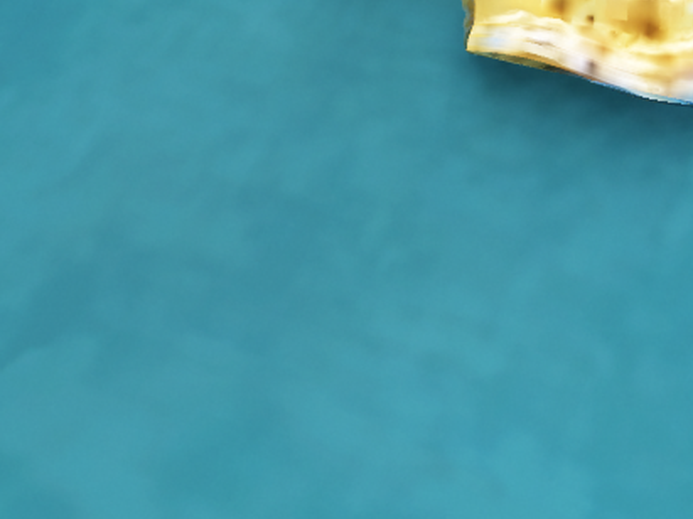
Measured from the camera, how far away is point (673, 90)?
235 mm

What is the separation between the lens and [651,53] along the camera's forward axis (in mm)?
240

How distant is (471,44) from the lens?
9.62 inches

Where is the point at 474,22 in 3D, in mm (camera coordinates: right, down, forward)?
(26, -48, 246)

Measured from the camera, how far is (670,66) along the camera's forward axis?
23.8 centimetres

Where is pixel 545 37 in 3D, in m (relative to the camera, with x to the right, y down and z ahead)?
(0.039, -0.044, 0.241)

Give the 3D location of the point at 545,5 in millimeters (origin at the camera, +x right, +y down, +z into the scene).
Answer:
(39, -50, 240)

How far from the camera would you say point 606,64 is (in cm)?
24.0

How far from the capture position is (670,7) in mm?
235

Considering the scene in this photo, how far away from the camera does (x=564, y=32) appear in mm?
241

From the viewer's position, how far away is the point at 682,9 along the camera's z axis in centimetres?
23.5

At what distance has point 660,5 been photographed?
0.773 ft
